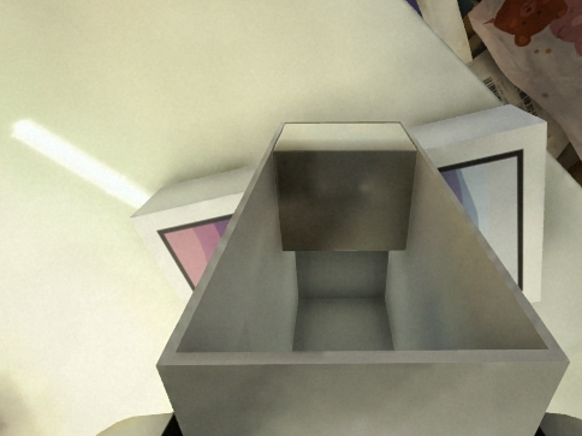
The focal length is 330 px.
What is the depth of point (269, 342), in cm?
7.2
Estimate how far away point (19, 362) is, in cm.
23.0
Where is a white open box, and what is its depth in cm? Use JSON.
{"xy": [355, 274], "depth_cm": 12.3}
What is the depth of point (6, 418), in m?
0.261
